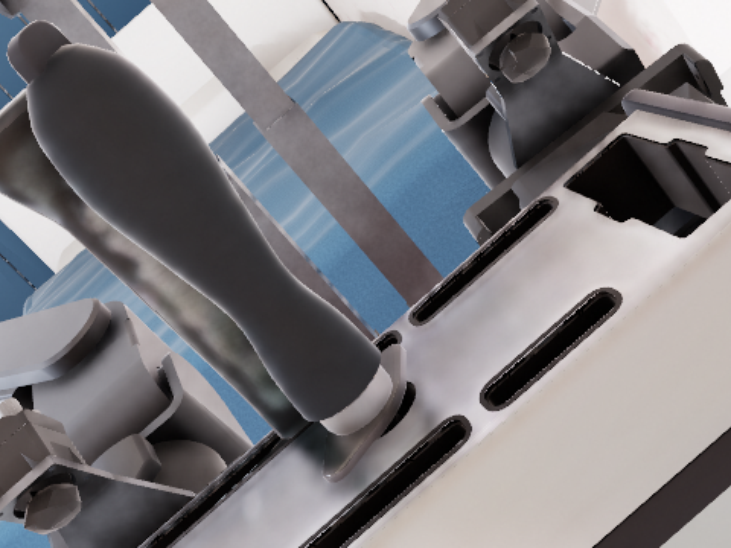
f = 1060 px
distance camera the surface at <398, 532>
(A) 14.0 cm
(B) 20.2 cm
(B) 20.2 cm

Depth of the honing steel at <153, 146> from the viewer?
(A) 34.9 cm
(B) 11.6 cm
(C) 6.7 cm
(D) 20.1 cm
(D) 20.1 cm

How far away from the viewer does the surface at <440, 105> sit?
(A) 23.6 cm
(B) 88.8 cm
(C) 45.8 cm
(C) 45.8 cm

